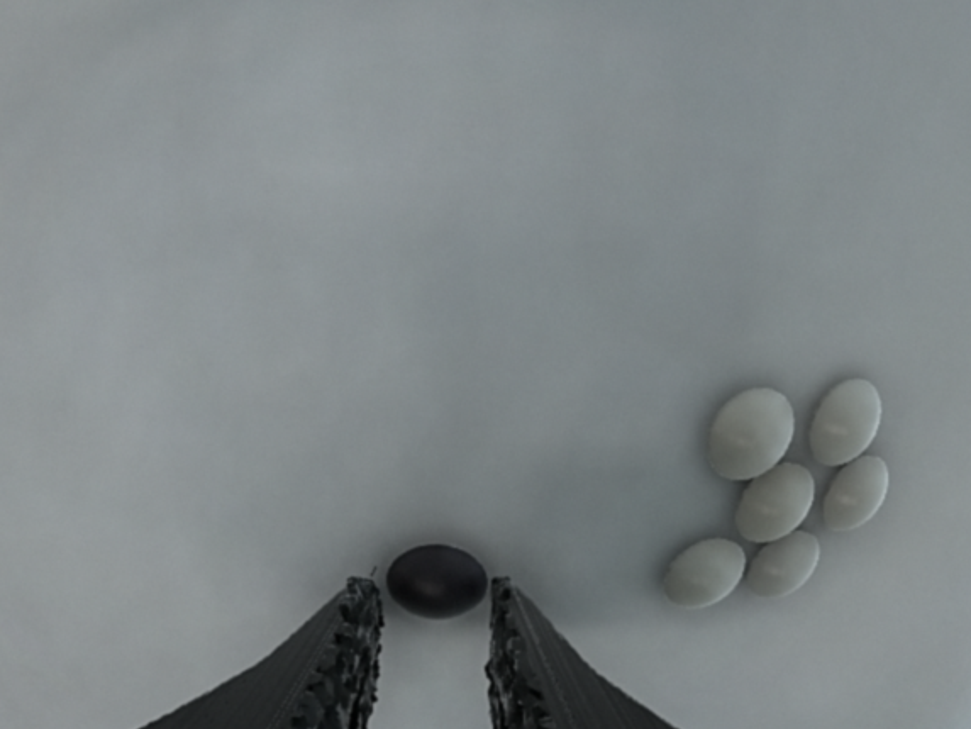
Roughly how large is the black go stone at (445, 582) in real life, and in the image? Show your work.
Physical span ≈ 1.8 cm
Edges: (386, 582), (487, 582)
Span in pixels = 487 - 386 = 101 px
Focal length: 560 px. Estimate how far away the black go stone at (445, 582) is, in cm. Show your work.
Distance = focal length · physical span / span in pixels = 560 · 1.8 / 101 = 10.0 cm
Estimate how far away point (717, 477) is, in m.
0.089
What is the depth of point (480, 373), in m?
0.083
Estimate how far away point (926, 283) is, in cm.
7.4
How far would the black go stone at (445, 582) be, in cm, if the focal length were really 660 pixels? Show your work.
Distance = focal length · physical span / span in pixels = 660 · 1.8 / 101 = 11.8 cm
